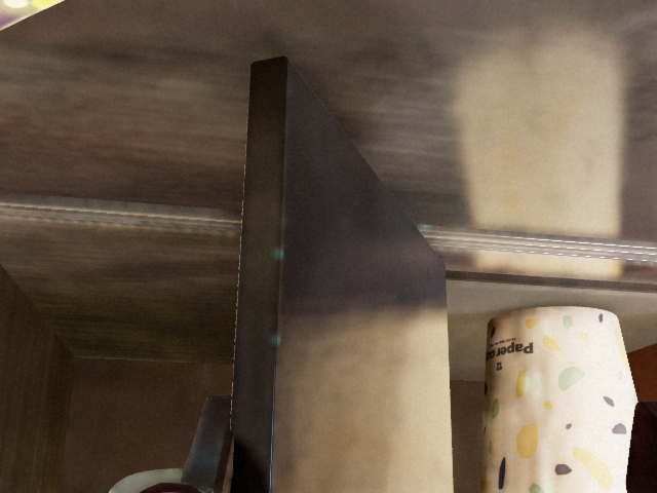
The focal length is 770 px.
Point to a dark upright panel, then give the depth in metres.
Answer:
(306, 279), 0.158 metres

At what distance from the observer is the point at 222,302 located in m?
0.36

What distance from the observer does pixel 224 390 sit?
0.51 meters

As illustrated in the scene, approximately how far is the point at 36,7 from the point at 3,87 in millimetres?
84

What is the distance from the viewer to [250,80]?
162 mm

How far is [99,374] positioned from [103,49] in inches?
14.26

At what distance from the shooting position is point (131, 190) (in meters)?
0.25

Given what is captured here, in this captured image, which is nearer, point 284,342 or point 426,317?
point 284,342

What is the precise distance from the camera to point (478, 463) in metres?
0.52

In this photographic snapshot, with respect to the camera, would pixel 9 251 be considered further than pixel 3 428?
No

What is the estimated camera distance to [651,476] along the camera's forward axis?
151 mm

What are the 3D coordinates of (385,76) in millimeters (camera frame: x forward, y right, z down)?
(181, 13, -40)

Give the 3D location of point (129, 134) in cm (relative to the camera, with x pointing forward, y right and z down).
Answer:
(21.1, -5.4, -3.1)

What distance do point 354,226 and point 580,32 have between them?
0.225 ft

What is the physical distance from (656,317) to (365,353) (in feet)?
0.73

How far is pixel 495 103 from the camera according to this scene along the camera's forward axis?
192 millimetres

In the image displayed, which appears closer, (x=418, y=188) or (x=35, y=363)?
(x=418, y=188)

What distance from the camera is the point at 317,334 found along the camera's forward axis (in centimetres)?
16.1
